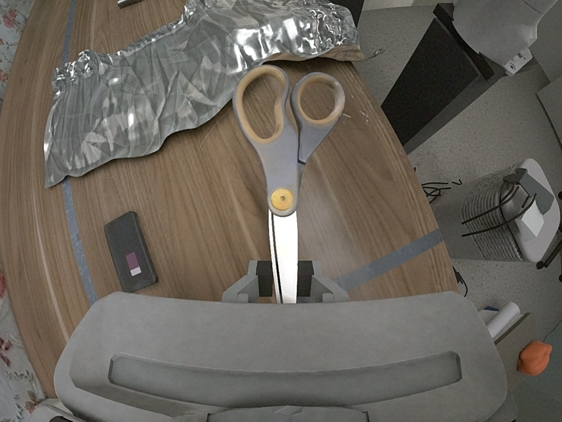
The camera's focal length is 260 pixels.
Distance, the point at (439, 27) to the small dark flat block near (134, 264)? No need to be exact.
63 cm
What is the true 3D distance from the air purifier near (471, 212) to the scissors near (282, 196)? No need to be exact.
90 cm
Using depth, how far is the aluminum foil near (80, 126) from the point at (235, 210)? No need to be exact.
30 cm
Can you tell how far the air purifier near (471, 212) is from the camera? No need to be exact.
75 cm
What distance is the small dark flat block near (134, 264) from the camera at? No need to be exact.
28 cm
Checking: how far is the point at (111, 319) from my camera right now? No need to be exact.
10 cm
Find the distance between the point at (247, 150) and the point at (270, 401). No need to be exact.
27 cm
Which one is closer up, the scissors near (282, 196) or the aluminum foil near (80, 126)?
The scissors
